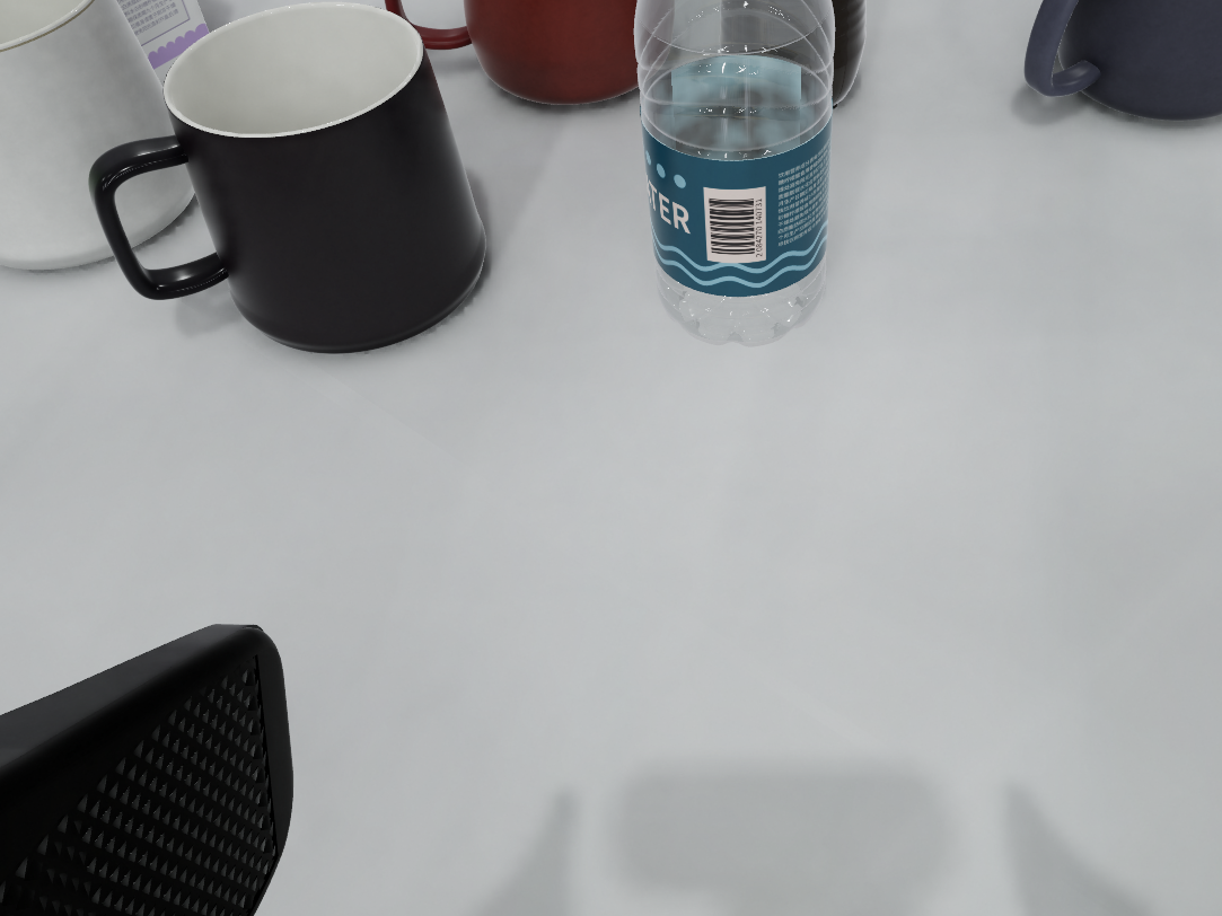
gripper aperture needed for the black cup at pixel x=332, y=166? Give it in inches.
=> ~4.5 in
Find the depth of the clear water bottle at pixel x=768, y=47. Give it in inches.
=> ~12.2 in
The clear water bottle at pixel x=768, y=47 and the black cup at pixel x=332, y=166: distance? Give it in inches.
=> ~5.5 in
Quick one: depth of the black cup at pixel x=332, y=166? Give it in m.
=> ~0.348 m
